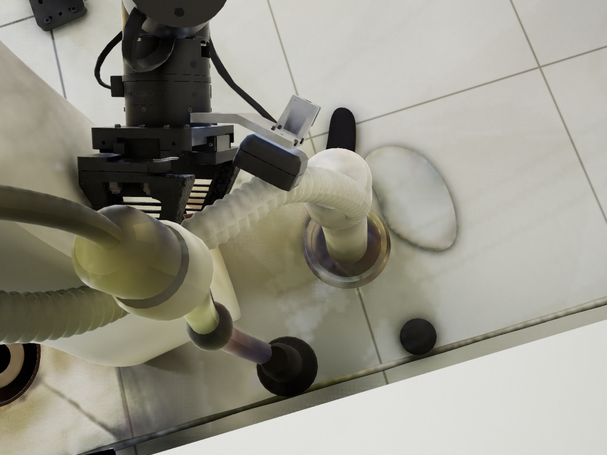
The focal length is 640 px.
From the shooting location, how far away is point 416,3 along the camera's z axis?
0.838 m

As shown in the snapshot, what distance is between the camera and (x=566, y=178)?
2.493ft

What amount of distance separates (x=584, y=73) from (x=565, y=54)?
0.034m

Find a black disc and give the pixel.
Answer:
[419, 330]

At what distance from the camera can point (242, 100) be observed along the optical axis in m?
0.831

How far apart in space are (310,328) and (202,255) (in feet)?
1.408

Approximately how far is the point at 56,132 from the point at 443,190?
19.30 inches

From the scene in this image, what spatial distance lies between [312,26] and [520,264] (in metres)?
0.407

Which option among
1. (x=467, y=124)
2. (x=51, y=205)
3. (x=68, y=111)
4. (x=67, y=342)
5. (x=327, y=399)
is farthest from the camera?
(x=467, y=124)

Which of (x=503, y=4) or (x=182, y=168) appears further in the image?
(x=503, y=4)

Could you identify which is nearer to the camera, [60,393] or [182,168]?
[182,168]

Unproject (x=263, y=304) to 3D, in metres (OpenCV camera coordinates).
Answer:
(-0.048, 0.092, 0.762)

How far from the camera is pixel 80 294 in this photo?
1.210 feet

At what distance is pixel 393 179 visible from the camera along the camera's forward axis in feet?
2.535

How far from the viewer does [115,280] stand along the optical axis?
0.927 ft

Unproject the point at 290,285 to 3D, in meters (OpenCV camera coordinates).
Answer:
(-0.016, 0.070, 0.764)

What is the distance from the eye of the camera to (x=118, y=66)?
86.2 centimetres

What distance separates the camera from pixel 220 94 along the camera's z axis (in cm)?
83.6

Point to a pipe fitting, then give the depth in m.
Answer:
(148, 249), 0.285 m

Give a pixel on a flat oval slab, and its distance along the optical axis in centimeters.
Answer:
[412, 212], 76.0 centimeters
